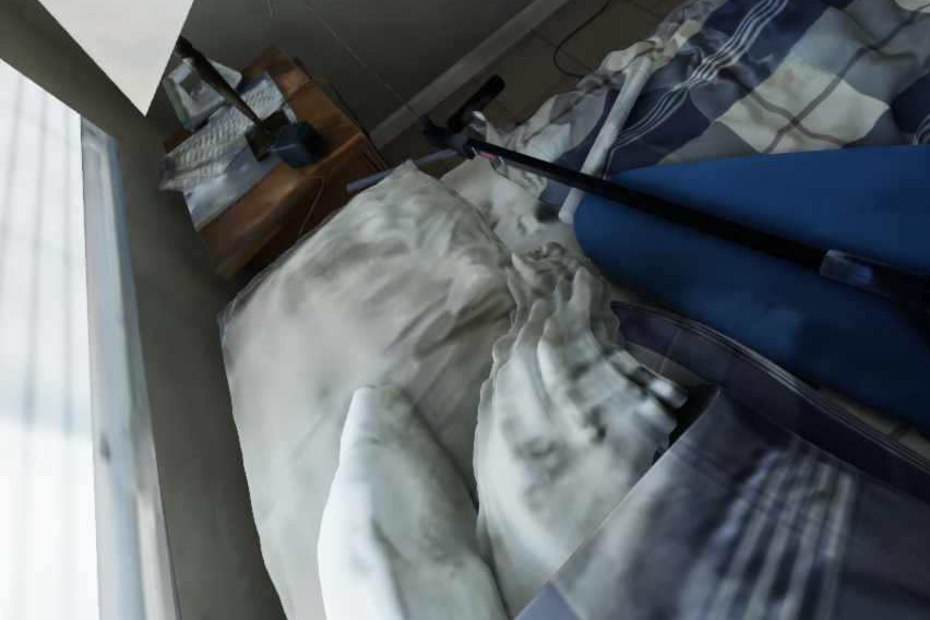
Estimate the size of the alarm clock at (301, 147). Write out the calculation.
Real span: about 10.3 cm
Edges: (281, 127), (316, 162)
Apparent span = sqrt((316 - 281)^2 + (162 - 127)^2) = 49 px
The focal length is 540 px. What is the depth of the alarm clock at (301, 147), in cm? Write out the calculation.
Depth = focal length * real span / apparent span = 540 * 10.3 / 49 = 113.5 cm
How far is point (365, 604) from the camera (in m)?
0.357
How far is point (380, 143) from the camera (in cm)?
211.0
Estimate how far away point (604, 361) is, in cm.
40.8
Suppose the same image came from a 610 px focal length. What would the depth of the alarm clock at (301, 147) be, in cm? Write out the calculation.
Depth = focal length * real span / apparent span = 610 * 10.3 / 49 = 128.2 cm
